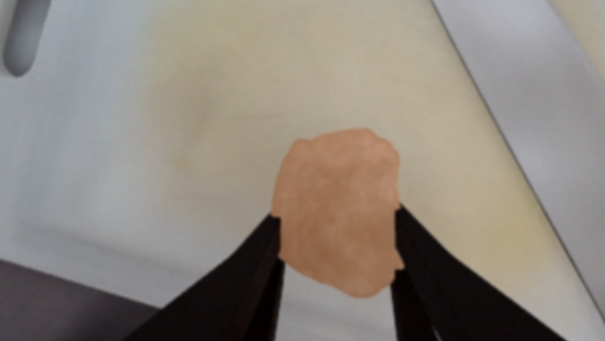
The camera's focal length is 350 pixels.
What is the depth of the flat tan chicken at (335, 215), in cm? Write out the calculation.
Real span ≈ 4.7 cm
Edge pixels: (332, 132), (339, 289)
Span in pixels = √((339 - 332)² + (289 - 132)²) = 157 px
Depth = focal length · real span / span in pixels = 350 · 4.7 / 157 = 10.5 cm
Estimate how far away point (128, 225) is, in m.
0.154
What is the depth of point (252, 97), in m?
0.152
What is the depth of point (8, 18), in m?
0.156
